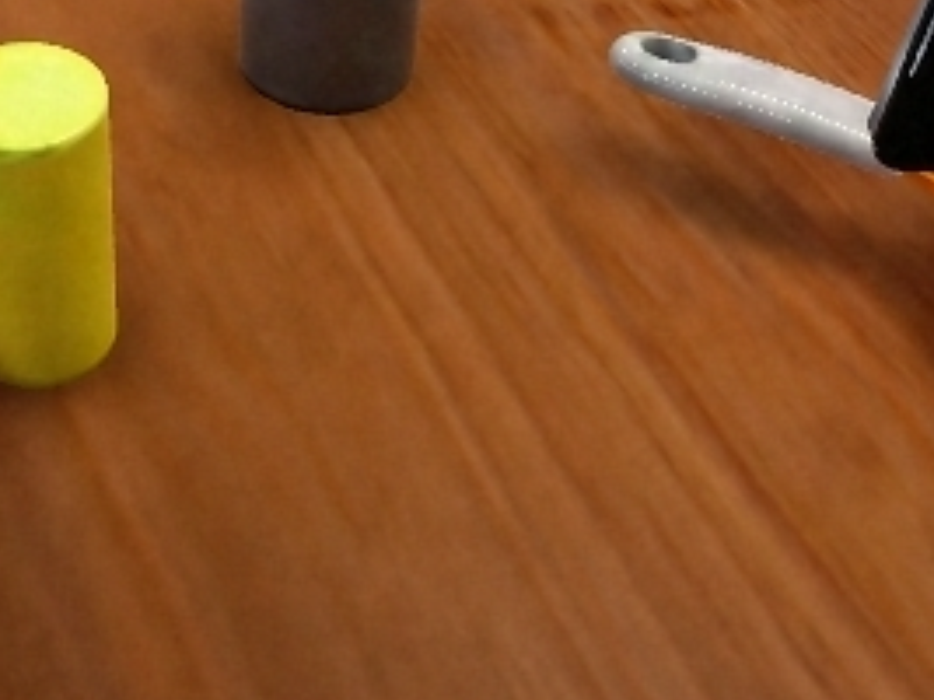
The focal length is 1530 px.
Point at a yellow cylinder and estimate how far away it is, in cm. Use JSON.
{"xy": [47, 292], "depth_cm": 27.5}
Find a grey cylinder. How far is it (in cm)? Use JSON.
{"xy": [327, 12], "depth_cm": 33.8}
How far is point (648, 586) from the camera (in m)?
0.266
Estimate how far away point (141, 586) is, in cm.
26.1
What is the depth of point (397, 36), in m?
0.350
